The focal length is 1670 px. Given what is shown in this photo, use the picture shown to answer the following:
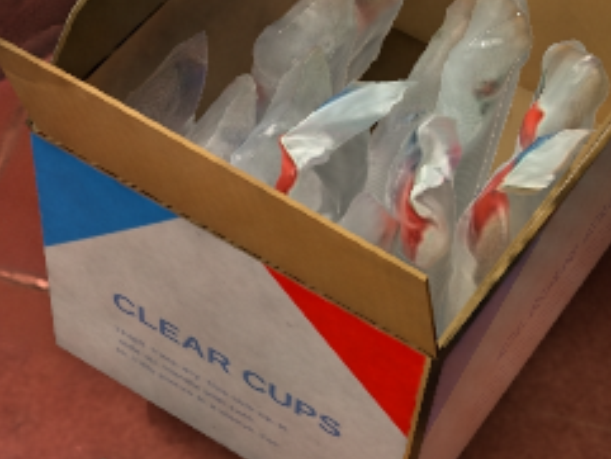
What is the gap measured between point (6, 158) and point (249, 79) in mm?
271

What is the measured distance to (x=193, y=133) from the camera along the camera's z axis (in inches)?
36.70

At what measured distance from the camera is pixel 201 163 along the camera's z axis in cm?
74.9

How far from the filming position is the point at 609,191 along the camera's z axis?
101.1cm

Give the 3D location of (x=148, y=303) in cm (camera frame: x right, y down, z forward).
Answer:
(-8.9, 4.2, 94.7)

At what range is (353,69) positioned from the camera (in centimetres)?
116.6

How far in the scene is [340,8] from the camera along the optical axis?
0.971 m

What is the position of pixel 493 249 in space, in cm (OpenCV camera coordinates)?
(9.9, 1.1, 88.3)

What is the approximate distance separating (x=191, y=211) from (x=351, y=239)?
0.495 feet

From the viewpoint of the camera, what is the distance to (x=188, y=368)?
0.978 meters

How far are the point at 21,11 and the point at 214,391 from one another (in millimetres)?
381

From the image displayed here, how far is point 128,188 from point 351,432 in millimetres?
185

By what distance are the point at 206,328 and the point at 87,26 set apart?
0.194m

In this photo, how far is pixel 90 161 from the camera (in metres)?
0.874

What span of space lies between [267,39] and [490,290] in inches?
8.02

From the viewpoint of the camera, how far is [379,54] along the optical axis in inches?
47.80

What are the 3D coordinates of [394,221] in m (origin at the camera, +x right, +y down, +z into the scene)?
(0.046, -0.004, 0.861)

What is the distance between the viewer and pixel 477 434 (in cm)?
104.5
